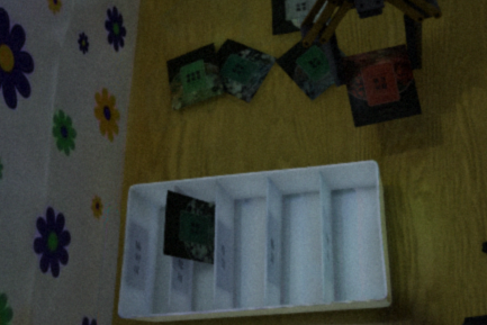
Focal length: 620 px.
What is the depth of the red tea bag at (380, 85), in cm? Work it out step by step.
Actual span ≈ 8.7 cm
Endpoints: (373, 50), (388, 121)
Span in pixels = √((388 − 373)² + (121 − 50)²) = 73 px
Depth = focal length × actual span ÷ span in pixels = 620 × 8.7 ÷ 73 = 73.9 cm
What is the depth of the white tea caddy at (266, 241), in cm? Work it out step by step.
Actual span ≈ 31.9 cm
Endpoints: (122, 254), (386, 232)
Span in pixels = √((386 − 122)² + (254 − 232)²) = 265 px
Depth = focal length × actual span ÷ span in pixels = 620 × 31.9 ÷ 265 = 74.6 cm
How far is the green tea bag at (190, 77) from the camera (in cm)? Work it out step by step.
Actual span ≈ 7.8 cm
Endpoints: (168, 85), (218, 68)
Span in pixels = √((218 − 168)² + (85 − 68)²) = 53 px
Depth = focal length × actual span ÷ span in pixels = 620 × 7.8 ÷ 53 = 91.2 cm
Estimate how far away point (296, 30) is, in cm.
90.1
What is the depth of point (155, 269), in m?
0.799
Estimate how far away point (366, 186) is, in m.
0.787
